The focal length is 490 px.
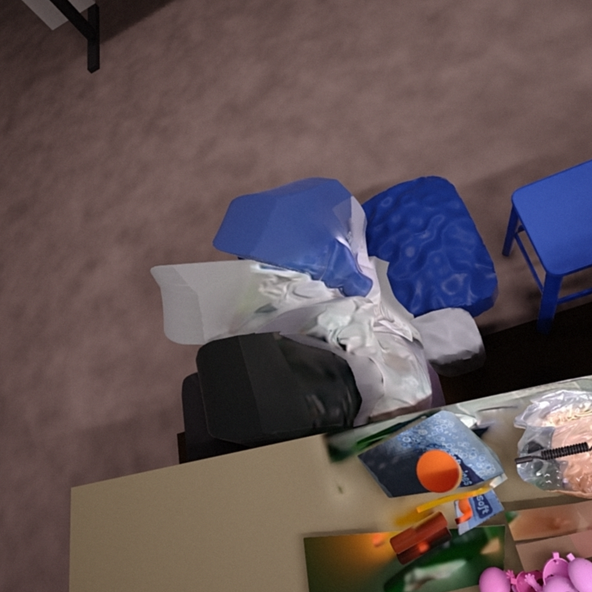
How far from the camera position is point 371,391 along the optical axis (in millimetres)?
1113

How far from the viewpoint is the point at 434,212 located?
1.531 metres

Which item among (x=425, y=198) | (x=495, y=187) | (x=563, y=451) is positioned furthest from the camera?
(x=495, y=187)

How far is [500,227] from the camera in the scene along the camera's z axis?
171.8 centimetres

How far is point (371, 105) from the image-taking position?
7.065 feet

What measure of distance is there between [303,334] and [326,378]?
119 millimetres

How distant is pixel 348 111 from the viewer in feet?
7.203

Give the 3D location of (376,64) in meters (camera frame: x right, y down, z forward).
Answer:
(0.364, -1.050, 2.229)

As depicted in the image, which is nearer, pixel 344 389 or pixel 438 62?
pixel 344 389

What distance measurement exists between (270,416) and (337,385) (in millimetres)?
171

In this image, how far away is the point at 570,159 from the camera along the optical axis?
5.590 feet

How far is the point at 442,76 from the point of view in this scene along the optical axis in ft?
6.740

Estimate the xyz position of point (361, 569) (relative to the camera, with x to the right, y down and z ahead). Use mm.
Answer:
(122, 513, 921)

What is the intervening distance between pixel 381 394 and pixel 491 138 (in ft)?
4.092

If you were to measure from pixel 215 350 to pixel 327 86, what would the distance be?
1551 mm

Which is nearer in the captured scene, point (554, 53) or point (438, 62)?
point (554, 53)

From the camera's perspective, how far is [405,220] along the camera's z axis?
155.1 cm

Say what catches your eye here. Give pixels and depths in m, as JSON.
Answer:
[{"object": "blue stool", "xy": [563, 240], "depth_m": 1.233}]
